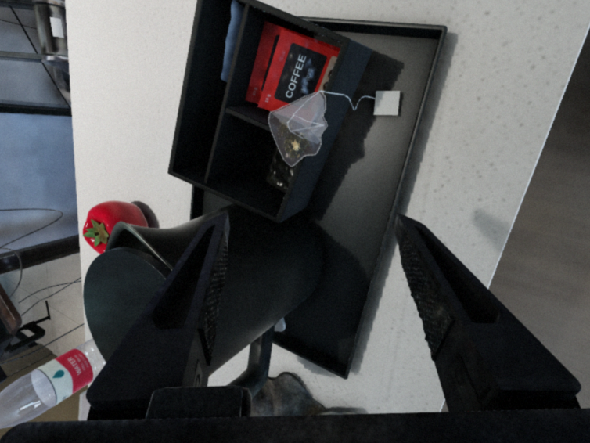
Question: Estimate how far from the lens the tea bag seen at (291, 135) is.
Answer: 251 mm

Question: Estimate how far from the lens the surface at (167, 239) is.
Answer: 237 mm

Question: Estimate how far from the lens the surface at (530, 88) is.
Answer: 255 mm

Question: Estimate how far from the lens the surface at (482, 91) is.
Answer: 269 mm

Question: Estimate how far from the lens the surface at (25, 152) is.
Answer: 1422 mm

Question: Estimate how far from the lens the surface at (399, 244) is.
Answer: 123 mm

